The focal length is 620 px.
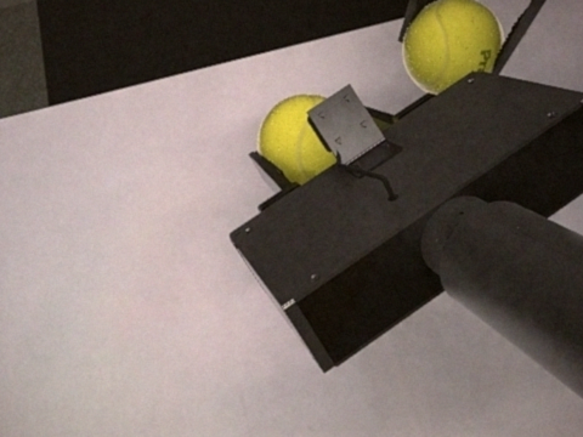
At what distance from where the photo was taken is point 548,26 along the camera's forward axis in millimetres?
539

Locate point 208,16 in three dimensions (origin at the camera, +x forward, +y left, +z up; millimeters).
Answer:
(780, 106, 258)

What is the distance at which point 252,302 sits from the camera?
47.4cm

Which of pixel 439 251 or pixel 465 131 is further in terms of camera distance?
pixel 465 131

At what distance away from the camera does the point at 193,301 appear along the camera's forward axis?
0.477 m

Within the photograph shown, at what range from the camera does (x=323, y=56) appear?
1.774ft

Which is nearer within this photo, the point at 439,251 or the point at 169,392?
the point at 439,251

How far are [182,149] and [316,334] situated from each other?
0.968ft

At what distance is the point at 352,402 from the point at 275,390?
5.7 cm

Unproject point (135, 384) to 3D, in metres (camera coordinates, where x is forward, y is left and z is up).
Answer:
(0.459, 0.118, -0.125)

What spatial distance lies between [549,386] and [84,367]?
0.342 m

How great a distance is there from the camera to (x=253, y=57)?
1.786 ft

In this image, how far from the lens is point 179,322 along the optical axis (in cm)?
47.2

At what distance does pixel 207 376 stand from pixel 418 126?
250 mm

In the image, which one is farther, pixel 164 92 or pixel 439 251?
pixel 164 92

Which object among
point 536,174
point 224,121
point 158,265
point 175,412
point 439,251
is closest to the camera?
point 439,251

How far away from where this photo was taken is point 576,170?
0.940ft

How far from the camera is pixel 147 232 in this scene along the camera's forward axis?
0.497 m

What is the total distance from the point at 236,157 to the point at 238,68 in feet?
0.280

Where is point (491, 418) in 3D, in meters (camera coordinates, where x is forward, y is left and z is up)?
(0.439, -0.140, -0.140)

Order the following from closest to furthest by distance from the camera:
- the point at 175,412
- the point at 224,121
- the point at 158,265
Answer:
the point at 175,412 < the point at 158,265 < the point at 224,121

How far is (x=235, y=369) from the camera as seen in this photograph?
0.458 meters

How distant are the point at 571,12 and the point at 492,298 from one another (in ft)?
1.373
